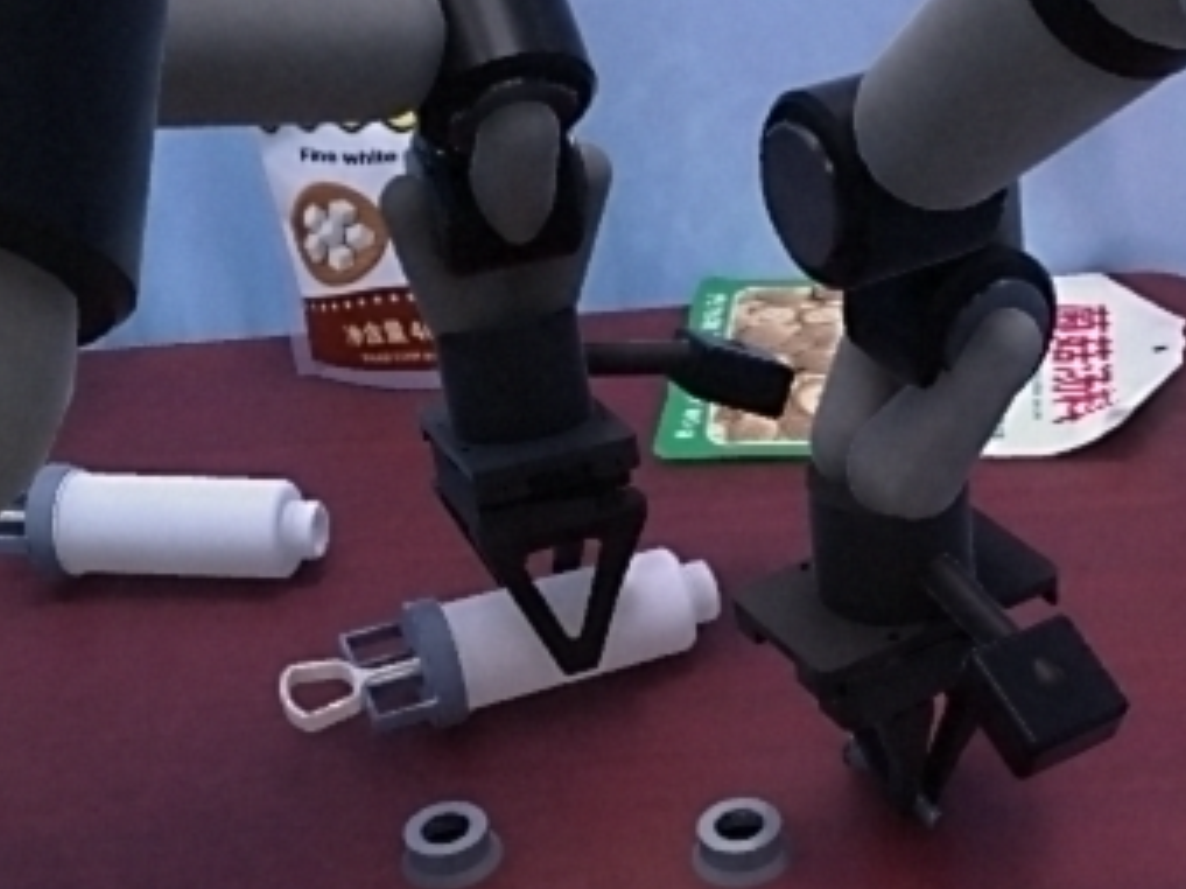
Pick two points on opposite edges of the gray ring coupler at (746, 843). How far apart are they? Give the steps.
Actual span: about 3.7 cm
Edges: (697, 843), (794, 843)
Span in pixels = 794 - 697 = 97 px
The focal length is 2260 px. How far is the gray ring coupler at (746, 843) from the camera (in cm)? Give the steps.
Distance from the camera = focal length * actual span / span in pixels = 2260 * 3.7 / 97 = 86.2 cm
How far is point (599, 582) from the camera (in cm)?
89.6
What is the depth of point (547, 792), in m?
0.881
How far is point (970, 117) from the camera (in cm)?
62.1
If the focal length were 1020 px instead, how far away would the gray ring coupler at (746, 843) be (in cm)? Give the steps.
Distance from the camera = focal length * actual span / span in pixels = 1020 * 3.7 / 97 = 38.9 cm
